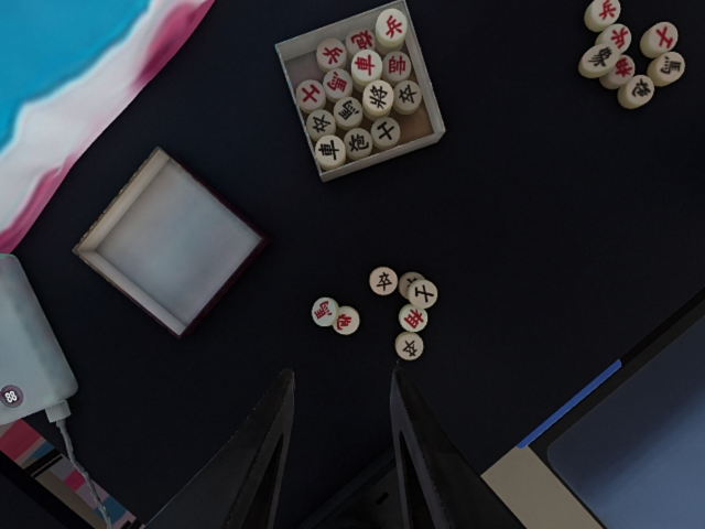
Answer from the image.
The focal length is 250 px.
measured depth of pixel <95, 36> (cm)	17.8
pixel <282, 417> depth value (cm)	7.8
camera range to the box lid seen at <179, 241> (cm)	24.6
